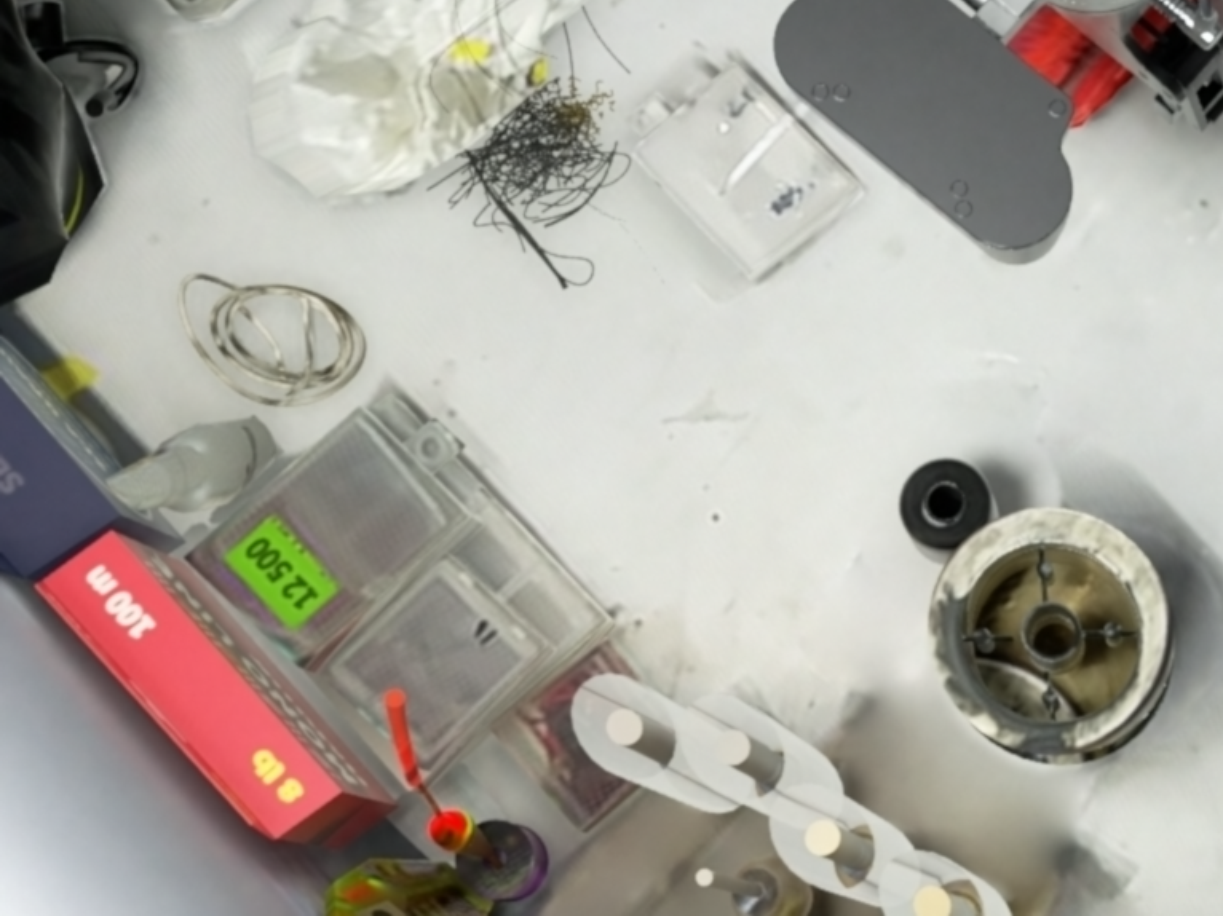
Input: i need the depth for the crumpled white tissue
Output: 4.8 ft.
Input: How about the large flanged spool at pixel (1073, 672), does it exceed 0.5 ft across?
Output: No.
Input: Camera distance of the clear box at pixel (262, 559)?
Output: 4.6 ft.
